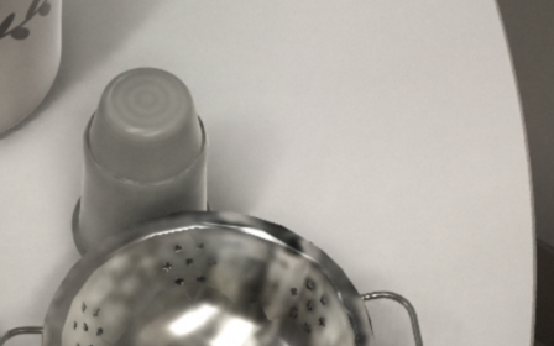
<question>how far away is pixel (271, 153) from the camera in this shot
[a] 39.7 in
[b] 61.0 in</question>
<answer>[a]</answer>
<question>Is the steel colander located at (145, 302) less than 20 in from the camera?
[a] No
[b] Yes</question>
<answer>[a]</answer>
<question>Estimate the camera's range to pixel (99, 268).
[a] 133.1 in
[b] 36.7 in
[c] 56.4 in
[d] 86.6 in</question>
<answer>[b]</answer>
<question>If I drew a straight line from pixel (174, 288) to the steel colander located at (145, 302), how long would it be?</question>
<answer>0.4 in</answer>
<question>For this image, determine the depth of pixel (379, 167).
[a] 74.2 in
[b] 39.6 in</question>
<answer>[b]</answer>
<question>What is the distance between pixel (76, 148) and pixel (99, 268), measured point to point?
[a] 3.3 in
[b] 11.9 in
[c] 6.2 in
[d] 22.7 in</question>
<answer>[a]</answer>
<question>What's the z-distance of pixel (174, 288) from the camera?
[a] 16.5 in
[b] 10.9 in
[c] 37.5 in
[d] 24.8 in</question>
<answer>[c]</answer>
